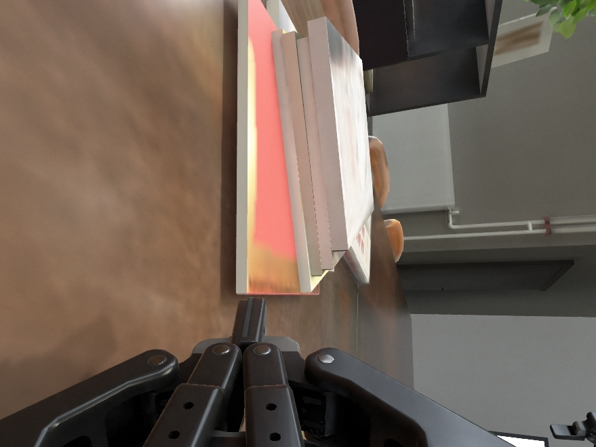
What is the two-direction offset between the gripper axis and the book @ (348,178)?
Answer: 0.083 m to the right / 0.025 m up
distance gripper fingertips→the red book @ (260,259)?
Answer: around 0.158 m
Under 0.2 m from my fingertips to the thin book @ (290,161)?
Answer: no
Looking at the wrist camera feed, what's the up/down separation between the spot at (253,165) and the gripper's pointing line?
Answer: 0.047 m up
